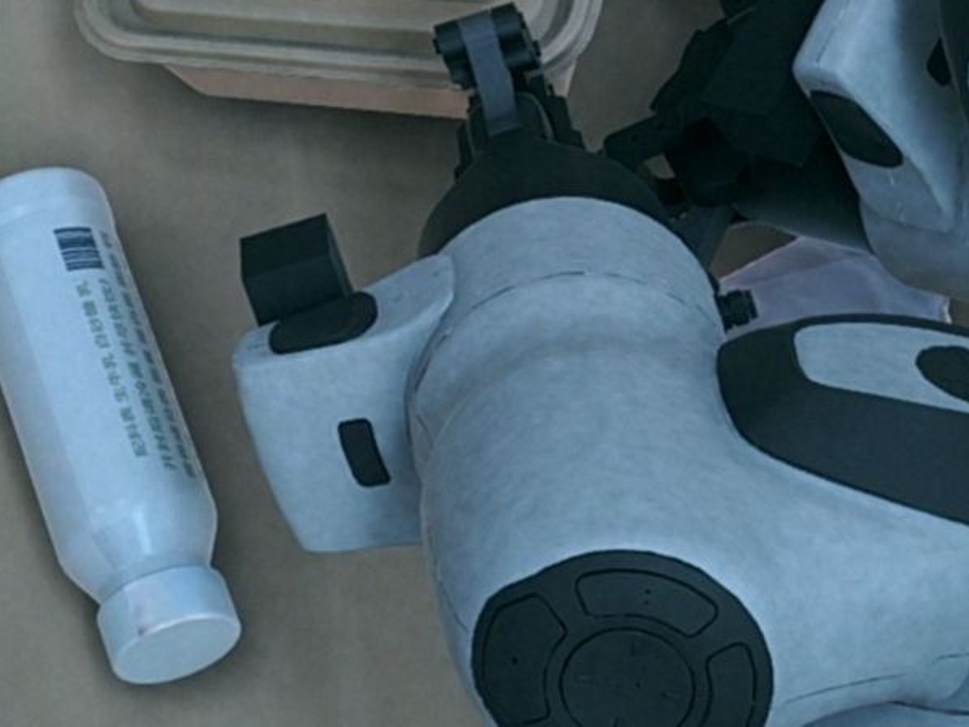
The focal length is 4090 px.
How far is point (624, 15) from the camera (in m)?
1.371
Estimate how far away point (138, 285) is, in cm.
135.6
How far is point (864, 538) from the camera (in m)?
0.985
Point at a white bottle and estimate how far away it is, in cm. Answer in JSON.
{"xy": [139, 495], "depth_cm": 126.3}
